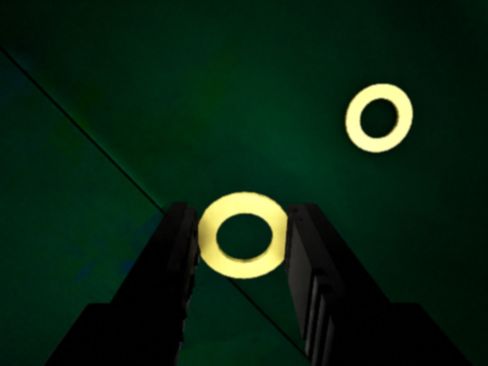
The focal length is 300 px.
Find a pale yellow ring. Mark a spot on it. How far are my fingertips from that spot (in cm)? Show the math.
Where the fingertips would meet: at (244, 232), depth ~ 7.4 cm
Pale yellow ring: at (261, 205), depth ~ 6.9 cm
Ahead = object depth - fingertip depth = 6.9 - 7.4 = -0.5 cm
Right of the fingertips ~ 0.4 cm
Down from the fingertips ~ -0.7 cm
Total distance = sqrt(ahead**2 + right**2 + down**2) = sqrt((-0.5)**2 + 0.4**2 + (-0.7)**2) = 0.9 cm
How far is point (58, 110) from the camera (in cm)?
9.9
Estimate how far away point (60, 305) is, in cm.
11.7
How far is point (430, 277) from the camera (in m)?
0.123
